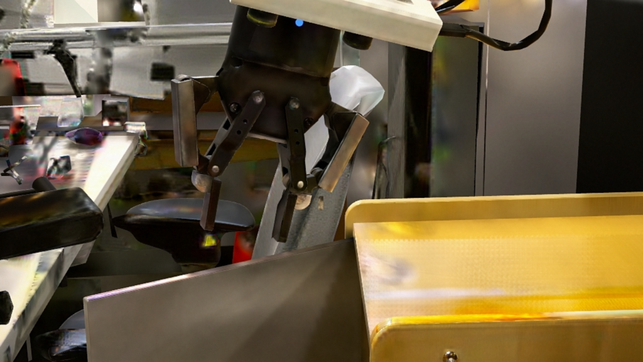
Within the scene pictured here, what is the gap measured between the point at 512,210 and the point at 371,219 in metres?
0.126

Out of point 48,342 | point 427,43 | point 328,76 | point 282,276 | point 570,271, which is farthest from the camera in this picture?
point 48,342

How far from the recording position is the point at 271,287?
84.3 cm

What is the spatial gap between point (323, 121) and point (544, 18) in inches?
35.68

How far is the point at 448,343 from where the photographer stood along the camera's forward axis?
0.631 m

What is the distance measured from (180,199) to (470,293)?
49.22 inches

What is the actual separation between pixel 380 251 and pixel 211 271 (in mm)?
138

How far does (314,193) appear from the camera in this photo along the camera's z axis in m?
1.266

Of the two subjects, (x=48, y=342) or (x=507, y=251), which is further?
(x=48, y=342)

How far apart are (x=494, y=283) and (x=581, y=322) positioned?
0.386ft

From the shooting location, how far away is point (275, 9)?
599 mm

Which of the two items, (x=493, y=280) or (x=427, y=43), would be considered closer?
(x=427, y=43)

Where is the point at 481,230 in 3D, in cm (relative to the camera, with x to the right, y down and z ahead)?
(13.7, 4.3, 86.4)

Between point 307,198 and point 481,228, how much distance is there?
0.215m

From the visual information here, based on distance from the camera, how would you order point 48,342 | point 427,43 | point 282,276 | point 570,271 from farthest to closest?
1. point 48,342
2. point 282,276
3. point 570,271
4. point 427,43

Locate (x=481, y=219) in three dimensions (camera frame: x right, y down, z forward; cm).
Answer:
(14.3, 3.4, 89.5)

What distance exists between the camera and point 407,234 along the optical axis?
2.816ft

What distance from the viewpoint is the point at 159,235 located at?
5.814 ft

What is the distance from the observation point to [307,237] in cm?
127.7

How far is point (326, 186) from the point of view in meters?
0.709

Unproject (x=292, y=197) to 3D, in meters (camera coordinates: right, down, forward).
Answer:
(-0.021, 0.012, 0.712)

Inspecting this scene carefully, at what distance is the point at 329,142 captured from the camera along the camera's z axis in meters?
0.730

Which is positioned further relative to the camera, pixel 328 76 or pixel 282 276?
pixel 282 276
